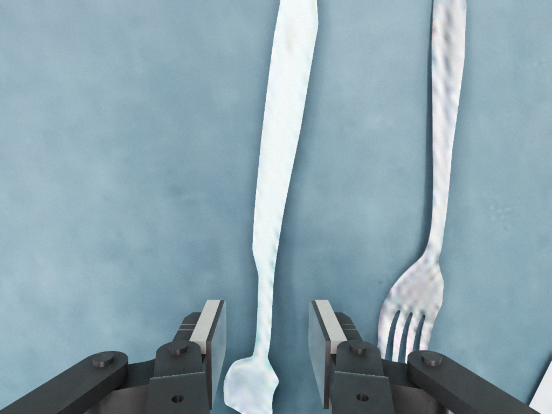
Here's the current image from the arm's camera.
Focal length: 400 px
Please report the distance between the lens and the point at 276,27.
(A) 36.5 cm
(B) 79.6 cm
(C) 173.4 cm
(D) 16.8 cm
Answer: (D)
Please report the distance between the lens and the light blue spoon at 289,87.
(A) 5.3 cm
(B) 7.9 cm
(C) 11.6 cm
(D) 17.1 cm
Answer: (D)
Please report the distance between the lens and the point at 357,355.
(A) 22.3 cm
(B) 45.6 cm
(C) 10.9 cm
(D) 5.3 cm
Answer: (C)
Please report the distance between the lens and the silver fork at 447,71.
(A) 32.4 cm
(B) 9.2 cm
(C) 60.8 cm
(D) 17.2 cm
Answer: (D)
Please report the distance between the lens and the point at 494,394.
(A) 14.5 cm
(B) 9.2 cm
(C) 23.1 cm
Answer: (B)
